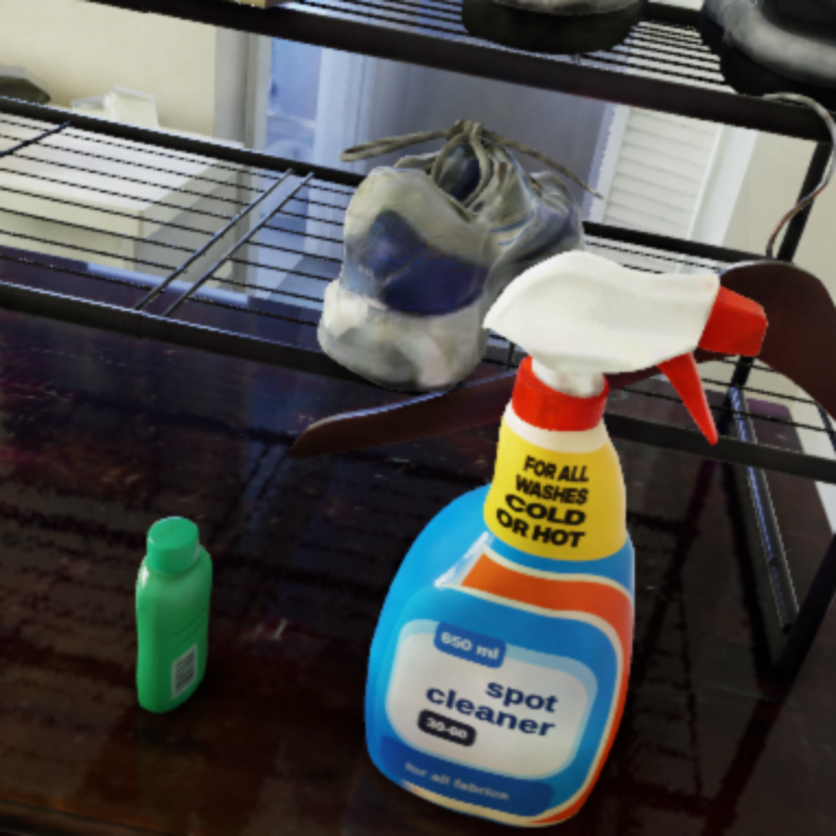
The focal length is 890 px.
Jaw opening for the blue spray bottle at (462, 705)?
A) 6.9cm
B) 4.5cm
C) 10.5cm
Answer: C
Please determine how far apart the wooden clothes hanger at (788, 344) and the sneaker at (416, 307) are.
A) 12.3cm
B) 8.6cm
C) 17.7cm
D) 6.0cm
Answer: C
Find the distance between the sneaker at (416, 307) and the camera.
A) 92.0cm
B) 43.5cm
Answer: B
